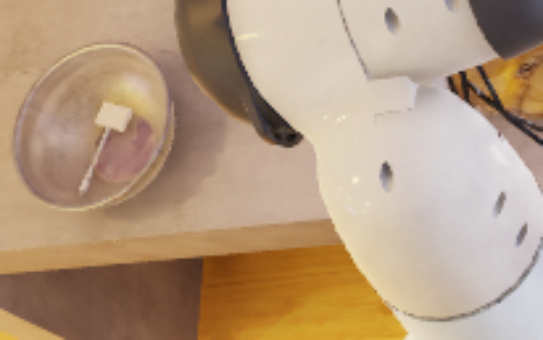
Prompt: Quick check: how far is the silver bowl at (67, 114) from pixel (54, 1)? [meters] Answer in JSON.
Response: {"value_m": 0.18}

Prompt: Tell me how far it is between pixel (243, 309) and pixel (336, 336). [meters] Answer in JSON.
Response: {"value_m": 0.17}

Prompt: Quick one: depth of the silver bowl at (67, 114)? [meters] Answer in JSON.
Response: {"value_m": 1.74}

